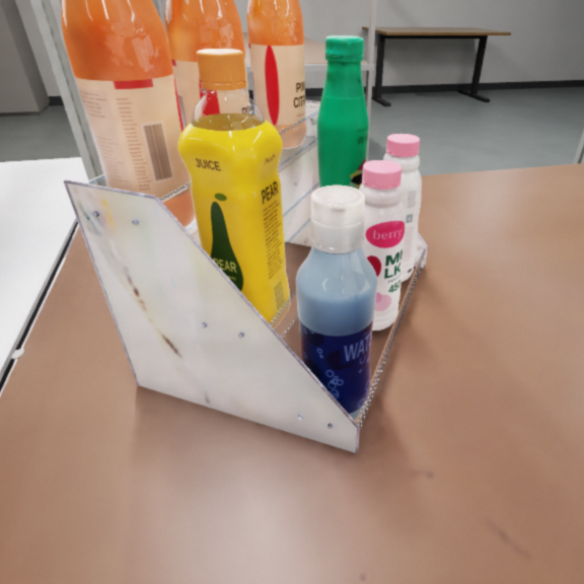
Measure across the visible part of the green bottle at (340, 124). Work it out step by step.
Actual size ~ 6.4 cm
Edge pixels: (316, 124), (369, 126)
Size in the image = sqrt((369 - 316)**2 + (126 - 124)**2) = 53 px
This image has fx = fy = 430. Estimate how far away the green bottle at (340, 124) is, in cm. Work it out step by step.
Distance from the camera = focal length * actual size / size in the image = 430 * 6.4 / 53 = 51.9 cm
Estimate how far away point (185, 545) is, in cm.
31.9
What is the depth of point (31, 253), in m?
0.664
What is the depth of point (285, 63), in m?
0.484
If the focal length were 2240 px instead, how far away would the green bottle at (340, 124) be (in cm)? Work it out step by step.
Distance from the camera = focal length * actual size / size in the image = 2240 * 6.4 / 53 = 270.5 cm
